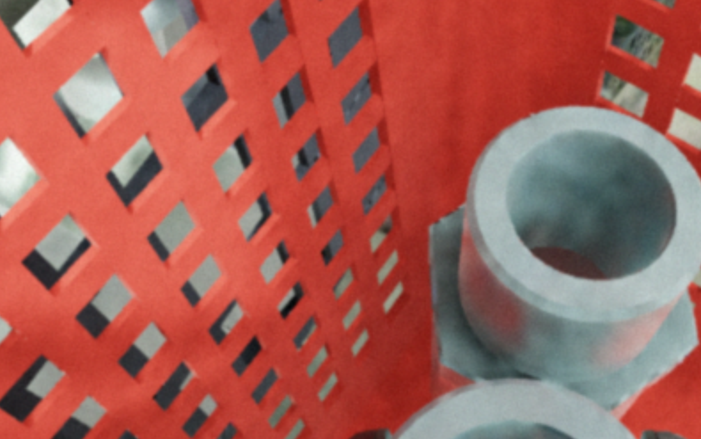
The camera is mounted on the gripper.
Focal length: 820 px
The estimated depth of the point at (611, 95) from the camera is 34.8 inches.
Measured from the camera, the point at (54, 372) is 8.3 inches away.
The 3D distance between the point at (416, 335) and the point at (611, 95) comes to 32.0 inches.
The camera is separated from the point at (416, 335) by 5.4 inches.
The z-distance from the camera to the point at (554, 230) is 4.1 inches.
